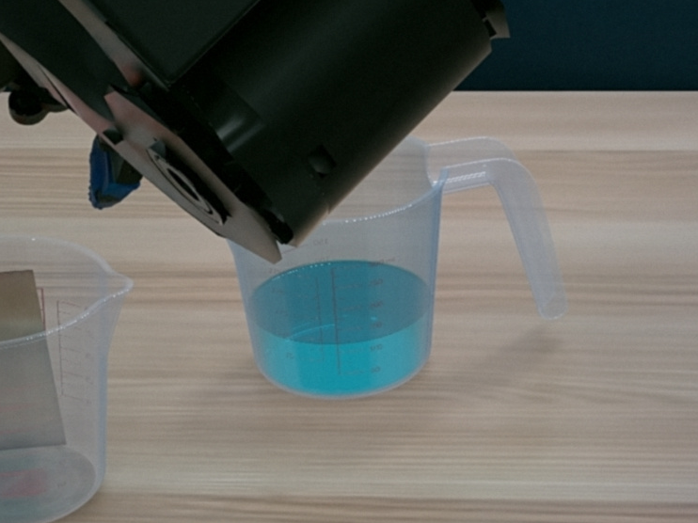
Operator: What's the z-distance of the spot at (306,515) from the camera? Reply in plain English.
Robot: From the lens, the spot at (306,515) is about 1.078 meters away.
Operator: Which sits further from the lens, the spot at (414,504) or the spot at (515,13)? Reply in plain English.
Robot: Of the spot at (515,13) and the spot at (414,504), the more distant from the viewpoint is the spot at (515,13).
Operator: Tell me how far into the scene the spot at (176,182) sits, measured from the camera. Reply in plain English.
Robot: The depth at the spot at (176,182) is 0.664 meters.
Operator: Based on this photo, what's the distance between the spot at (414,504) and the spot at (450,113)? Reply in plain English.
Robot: The vector from the spot at (414,504) to the spot at (450,113) has a length of 0.378 meters.
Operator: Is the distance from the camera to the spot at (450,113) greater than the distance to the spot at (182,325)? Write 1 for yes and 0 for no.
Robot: 1
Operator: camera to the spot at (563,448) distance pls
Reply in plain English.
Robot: The estimated depth of the spot at (563,448) from the camera is 1.113 meters.
